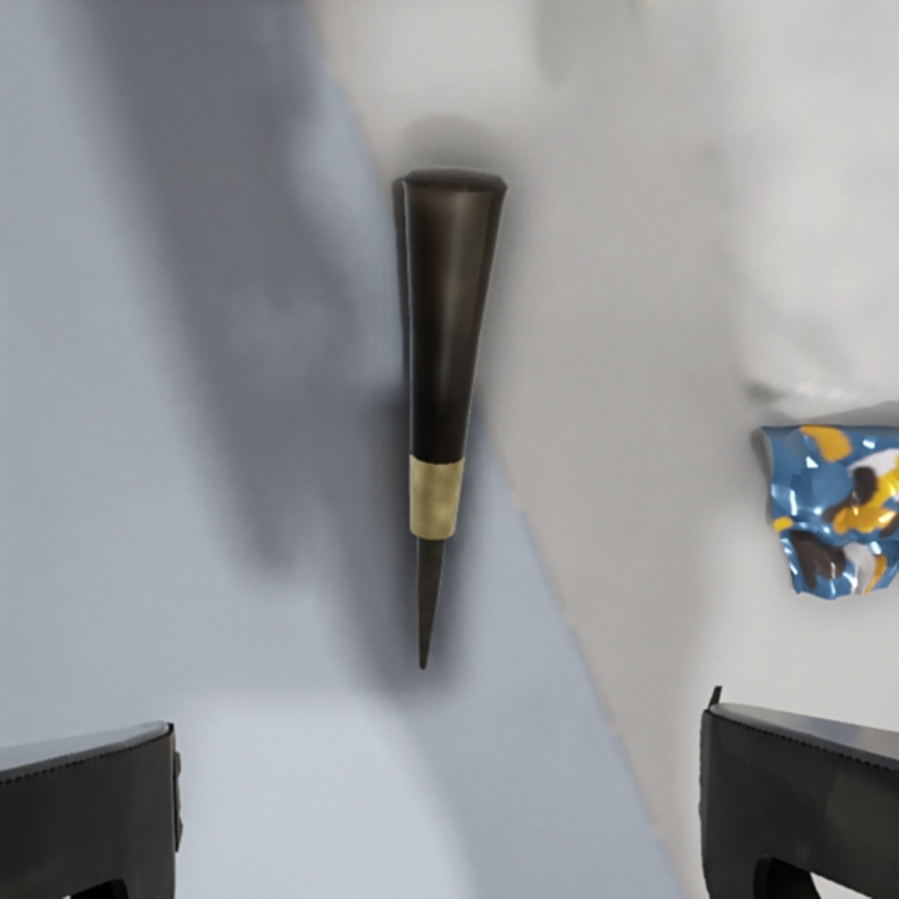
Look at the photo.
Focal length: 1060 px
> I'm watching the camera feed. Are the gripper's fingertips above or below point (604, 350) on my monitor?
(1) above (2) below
(2)
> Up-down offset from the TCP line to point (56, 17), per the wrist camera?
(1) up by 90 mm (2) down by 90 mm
(1)
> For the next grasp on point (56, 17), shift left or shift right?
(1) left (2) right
(1)
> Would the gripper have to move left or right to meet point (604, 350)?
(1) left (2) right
(2)
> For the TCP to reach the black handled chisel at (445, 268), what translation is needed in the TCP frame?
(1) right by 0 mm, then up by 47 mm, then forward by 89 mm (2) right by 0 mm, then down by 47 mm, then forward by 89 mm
(1)
